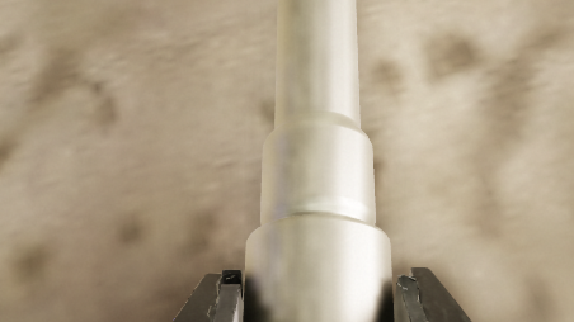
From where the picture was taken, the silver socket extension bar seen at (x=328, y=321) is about 9.7 centimetres away.
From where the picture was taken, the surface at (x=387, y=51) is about 14.3 centimetres away.
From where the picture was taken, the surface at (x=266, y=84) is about 14.2 centimetres away.
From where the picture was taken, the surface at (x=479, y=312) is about 12.1 centimetres away.
